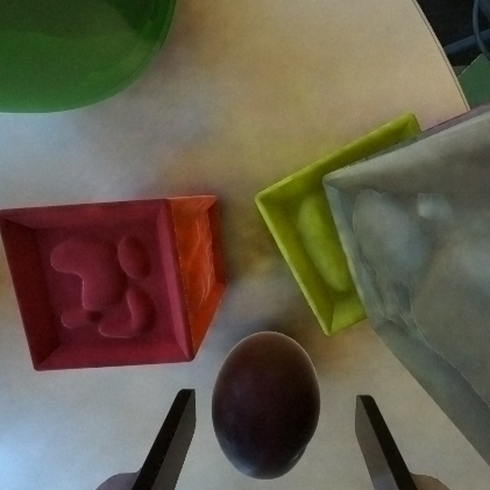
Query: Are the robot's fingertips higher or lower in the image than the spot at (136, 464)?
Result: higher
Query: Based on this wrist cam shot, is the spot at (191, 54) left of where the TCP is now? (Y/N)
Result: Y
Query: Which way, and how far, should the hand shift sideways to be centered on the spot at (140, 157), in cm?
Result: 7.5 to the left
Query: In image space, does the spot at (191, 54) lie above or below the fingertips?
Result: above
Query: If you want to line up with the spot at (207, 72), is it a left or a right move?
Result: left
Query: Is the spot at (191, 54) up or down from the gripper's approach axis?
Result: up
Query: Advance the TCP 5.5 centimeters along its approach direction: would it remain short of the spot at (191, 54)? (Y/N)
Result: N
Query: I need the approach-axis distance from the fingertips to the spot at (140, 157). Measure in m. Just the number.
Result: 0.024
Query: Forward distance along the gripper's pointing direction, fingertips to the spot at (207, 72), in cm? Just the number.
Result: 2.5
